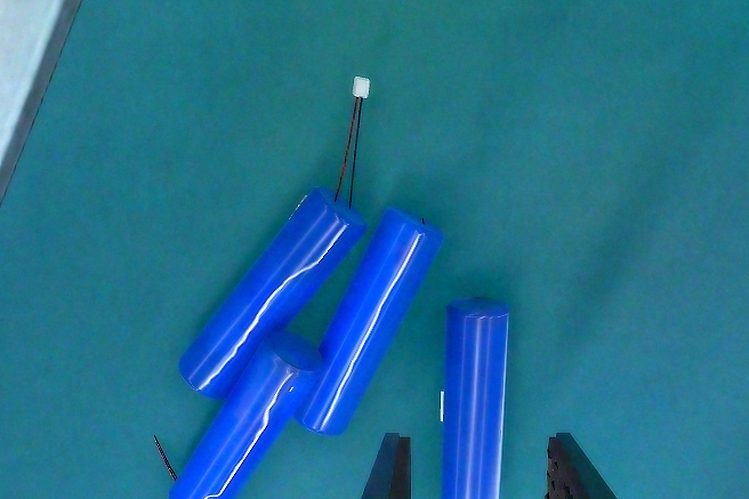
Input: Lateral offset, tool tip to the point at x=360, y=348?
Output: Looks like 3.2 cm left.
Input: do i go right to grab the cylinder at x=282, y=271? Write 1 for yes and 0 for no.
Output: 0
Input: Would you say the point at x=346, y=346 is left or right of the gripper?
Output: Left for the point at x=346, y=346.
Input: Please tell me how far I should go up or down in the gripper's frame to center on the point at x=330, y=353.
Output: You'd move 2.6 cm up.
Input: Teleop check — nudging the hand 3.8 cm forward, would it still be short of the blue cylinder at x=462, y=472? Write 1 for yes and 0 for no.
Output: 0
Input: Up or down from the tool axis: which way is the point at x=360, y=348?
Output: The gripper should go up.
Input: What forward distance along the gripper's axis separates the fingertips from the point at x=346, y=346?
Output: Looks like 2.1 cm.
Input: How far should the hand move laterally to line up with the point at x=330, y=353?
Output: It comes to 4.0 cm left.
